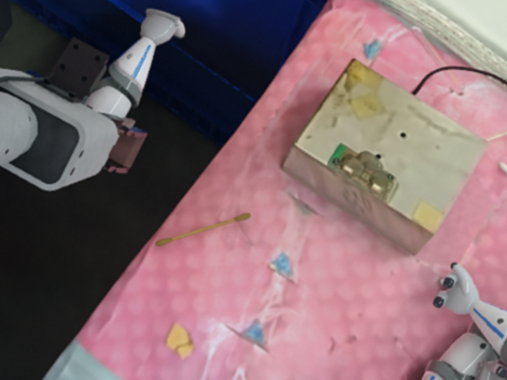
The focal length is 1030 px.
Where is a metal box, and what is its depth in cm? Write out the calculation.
Position in the image: (368, 115)
Opposite edges: (315, 110), (455, 201)
Size in the image = √((455 - 315)² + (201 - 110)²) = 167 px
True size ≈ 12.3 cm
Distance = focal length × true size / size in the image = 1030 × 12.3 / 167 = 75.9 cm
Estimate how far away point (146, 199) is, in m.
1.521
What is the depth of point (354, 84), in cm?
80.0
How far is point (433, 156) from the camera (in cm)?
77.9
